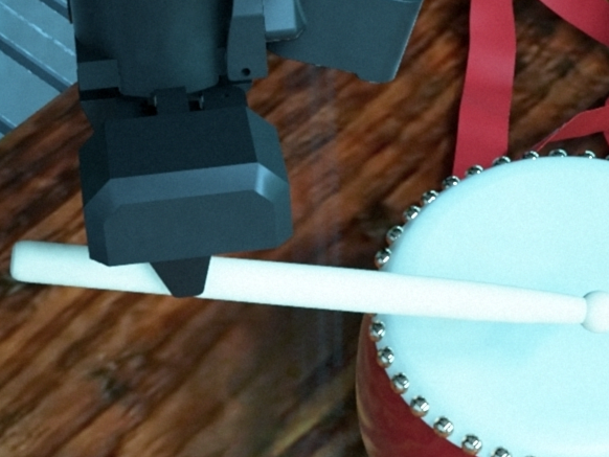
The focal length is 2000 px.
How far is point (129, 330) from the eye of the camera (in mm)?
948

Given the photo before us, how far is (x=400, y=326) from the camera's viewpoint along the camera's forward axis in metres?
0.797

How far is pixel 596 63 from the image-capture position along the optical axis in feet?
3.454

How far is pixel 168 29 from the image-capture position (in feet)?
2.057

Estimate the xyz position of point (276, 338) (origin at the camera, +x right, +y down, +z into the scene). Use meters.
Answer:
(-0.013, 0.052, 0.942)

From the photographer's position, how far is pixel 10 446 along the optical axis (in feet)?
2.977

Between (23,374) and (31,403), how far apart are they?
0.017 meters

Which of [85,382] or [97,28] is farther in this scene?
[85,382]

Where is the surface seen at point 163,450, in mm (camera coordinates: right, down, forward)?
(-64, 100, 904)

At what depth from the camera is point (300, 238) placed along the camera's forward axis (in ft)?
3.219

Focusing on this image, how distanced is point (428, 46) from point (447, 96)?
3.8 centimetres

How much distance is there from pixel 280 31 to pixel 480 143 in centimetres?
38.9

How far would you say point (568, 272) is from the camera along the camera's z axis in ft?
2.658

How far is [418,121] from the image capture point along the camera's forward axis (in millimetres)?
1029

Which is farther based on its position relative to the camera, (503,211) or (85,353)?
(85,353)

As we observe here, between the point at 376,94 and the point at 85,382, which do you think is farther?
the point at 376,94

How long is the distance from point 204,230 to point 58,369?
35.8 cm
